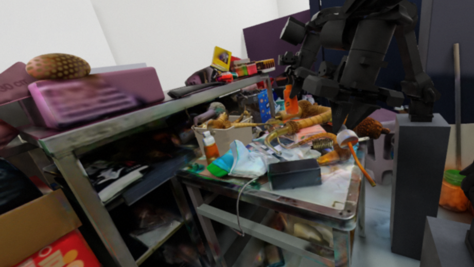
Q1. How long is it, the black rectangular block?
(A) 8.4 in
(B) 5.1 in
A1. B

Q2. I'm curious how wide the purple rectangular container seen at [52, 110] is.
(A) 10.2 in
(B) 4.7 in
A2. B

Q3. Distance between the small pipe seen at [338, 151] and the long thin pole seen at [457, 76] please
(A) 64.5 in
(B) 36.9 in
A3. B

